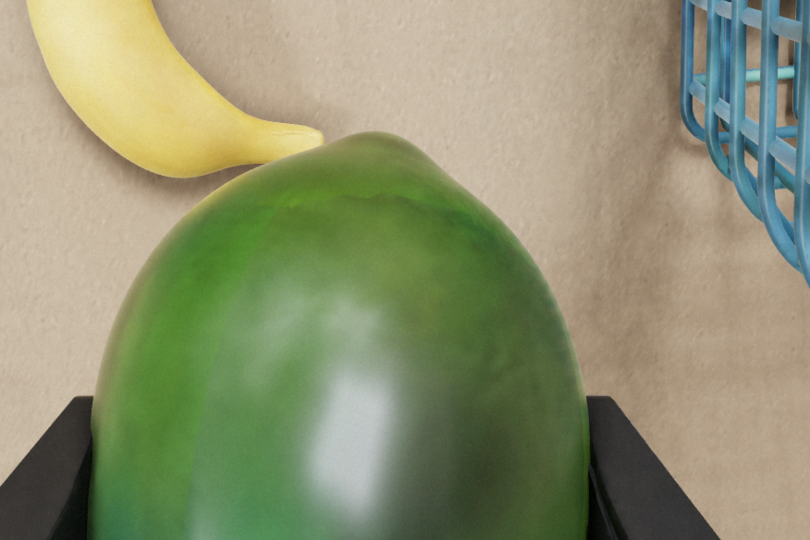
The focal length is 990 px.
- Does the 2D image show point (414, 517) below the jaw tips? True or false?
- True.
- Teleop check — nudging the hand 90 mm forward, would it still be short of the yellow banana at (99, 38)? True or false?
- True.
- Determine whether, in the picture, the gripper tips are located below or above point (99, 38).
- Below.
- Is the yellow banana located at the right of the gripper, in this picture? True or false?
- False.
